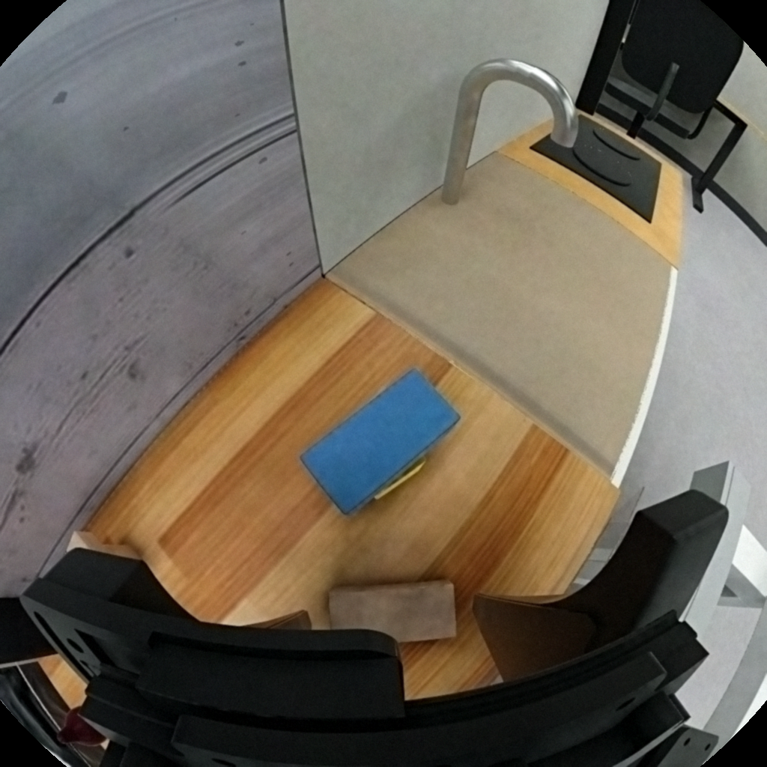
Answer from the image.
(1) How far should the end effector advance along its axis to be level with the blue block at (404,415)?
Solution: Still 1.9 centimeters.
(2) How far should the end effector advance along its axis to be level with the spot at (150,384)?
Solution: Still 5.0 centimeters.
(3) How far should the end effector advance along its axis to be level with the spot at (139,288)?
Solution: Still 2.2 centimeters.
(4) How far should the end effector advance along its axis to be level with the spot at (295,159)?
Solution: Still 5.4 centimeters.
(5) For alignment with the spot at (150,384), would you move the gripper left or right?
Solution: Left, that's it.
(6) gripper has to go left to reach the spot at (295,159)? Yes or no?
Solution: yes
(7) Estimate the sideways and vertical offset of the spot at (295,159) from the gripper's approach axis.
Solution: Shift 4.2 centimeters to the left and 20.3 centimeters up.
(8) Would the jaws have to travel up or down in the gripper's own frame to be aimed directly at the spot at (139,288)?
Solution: The gripper should go up.
